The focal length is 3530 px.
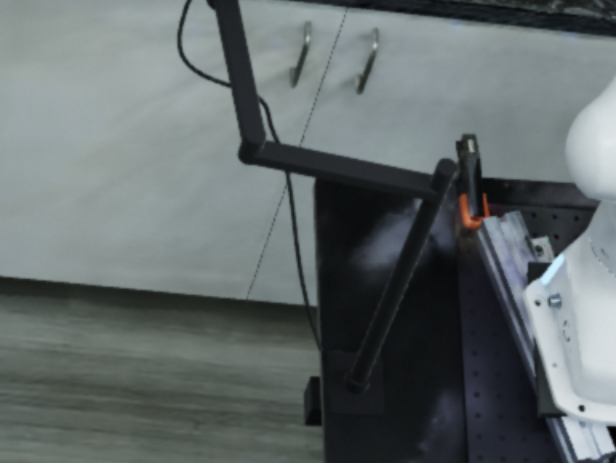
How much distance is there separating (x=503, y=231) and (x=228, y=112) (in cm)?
48.9

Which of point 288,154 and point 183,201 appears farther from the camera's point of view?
point 183,201

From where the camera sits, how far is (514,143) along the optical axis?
4.326 m

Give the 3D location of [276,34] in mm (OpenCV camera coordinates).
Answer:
(-37, -229, 4119)

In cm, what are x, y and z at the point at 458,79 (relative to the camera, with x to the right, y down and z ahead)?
(17.9, -18.1, 420.0)

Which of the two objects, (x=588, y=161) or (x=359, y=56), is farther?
(x=359, y=56)

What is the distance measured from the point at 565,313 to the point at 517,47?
0.442 meters

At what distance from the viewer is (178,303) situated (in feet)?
15.678

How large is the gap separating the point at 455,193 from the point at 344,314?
0.211 m

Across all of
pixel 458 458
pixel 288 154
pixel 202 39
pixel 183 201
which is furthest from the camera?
pixel 183 201

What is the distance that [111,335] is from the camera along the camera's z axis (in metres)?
4.737

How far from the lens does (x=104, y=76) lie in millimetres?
4203

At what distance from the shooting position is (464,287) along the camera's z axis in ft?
12.872

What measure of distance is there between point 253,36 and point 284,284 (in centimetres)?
60.0

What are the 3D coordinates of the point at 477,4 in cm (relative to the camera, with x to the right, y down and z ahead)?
(19.4, -26.0, 404.0)

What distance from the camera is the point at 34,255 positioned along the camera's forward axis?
458.4 centimetres

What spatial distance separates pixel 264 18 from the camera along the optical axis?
409.0cm

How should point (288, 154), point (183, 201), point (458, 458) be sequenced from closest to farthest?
point (288, 154), point (458, 458), point (183, 201)

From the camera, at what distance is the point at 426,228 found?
353.3 cm

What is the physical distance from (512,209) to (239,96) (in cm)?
61.4

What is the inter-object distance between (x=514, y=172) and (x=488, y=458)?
64.8 centimetres

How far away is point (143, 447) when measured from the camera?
4.664 m

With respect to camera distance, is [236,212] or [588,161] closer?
[588,161]
